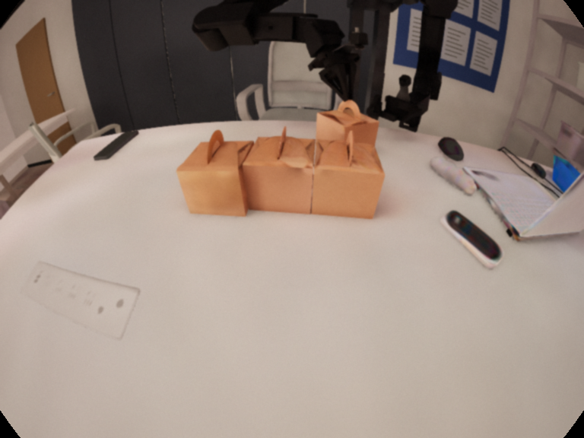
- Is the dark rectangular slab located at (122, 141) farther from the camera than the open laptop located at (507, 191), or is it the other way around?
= dark rectangular slab
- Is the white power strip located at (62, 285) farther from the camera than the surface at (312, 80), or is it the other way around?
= surface at (312, 80)
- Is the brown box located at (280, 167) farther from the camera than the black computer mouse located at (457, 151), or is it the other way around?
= black computer mouse
